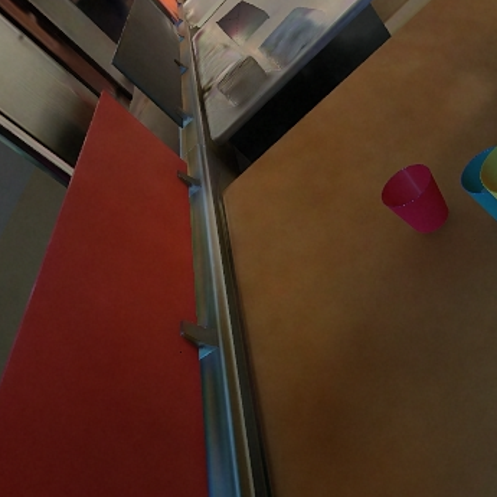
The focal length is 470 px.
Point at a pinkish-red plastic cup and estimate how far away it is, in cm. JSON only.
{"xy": [417, 205], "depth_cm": 66.8}
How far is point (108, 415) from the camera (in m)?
0.599
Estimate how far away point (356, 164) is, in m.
0.955
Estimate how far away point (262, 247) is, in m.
1.038
